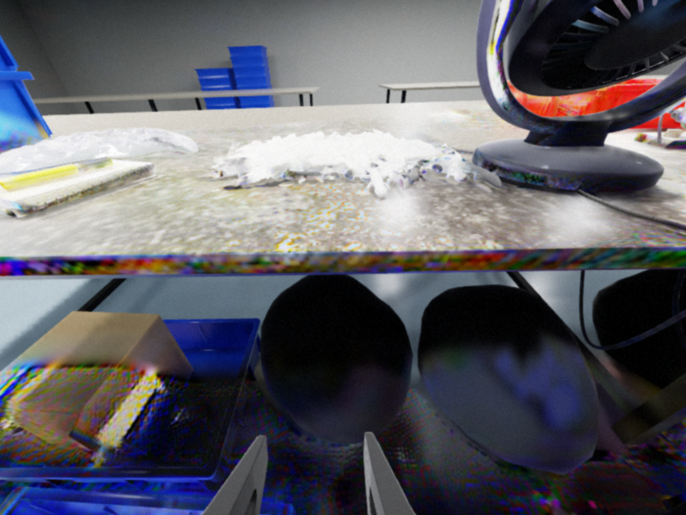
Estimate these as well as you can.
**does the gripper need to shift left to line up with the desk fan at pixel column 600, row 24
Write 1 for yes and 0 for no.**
0

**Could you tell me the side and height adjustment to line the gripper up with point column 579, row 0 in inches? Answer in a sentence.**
To center point column 579, row 0 on the tool axis, the gripper moves 8.6 inches to the right and 9.9 inches up.

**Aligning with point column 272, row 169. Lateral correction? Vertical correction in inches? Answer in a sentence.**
To line the gripper up with point column 272, row 169, it should move 2.8 inches to the left and 4.5 inches up.

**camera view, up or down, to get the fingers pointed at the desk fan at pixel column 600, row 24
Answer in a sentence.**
For pointing at the desk fan at pixel column 600, row 24, the required shift in the wrist image is up.

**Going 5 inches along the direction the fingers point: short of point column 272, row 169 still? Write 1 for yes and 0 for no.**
1

